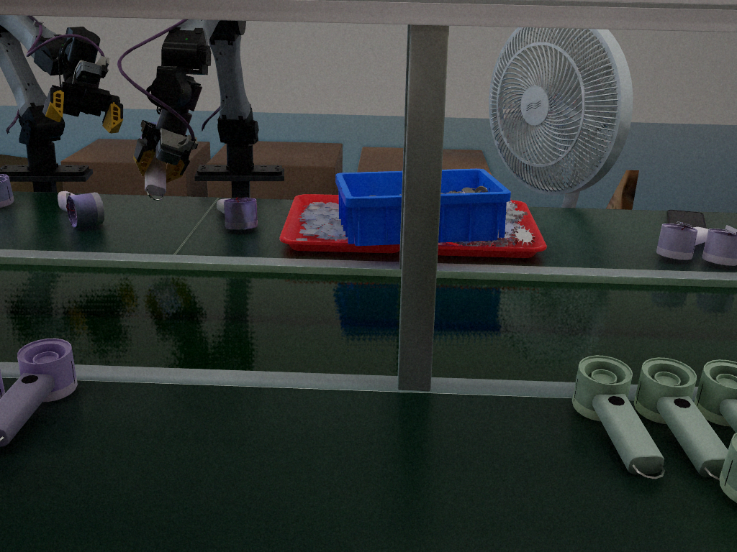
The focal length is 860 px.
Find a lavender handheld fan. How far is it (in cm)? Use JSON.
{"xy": [244, 210], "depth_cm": 167.1}
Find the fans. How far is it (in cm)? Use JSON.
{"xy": [721, 248], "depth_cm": 153.5}
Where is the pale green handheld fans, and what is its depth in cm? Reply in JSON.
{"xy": [717, 397], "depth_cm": 101.0}
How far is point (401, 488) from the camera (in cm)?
88.9
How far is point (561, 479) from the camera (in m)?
0.911
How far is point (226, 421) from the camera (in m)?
1.008
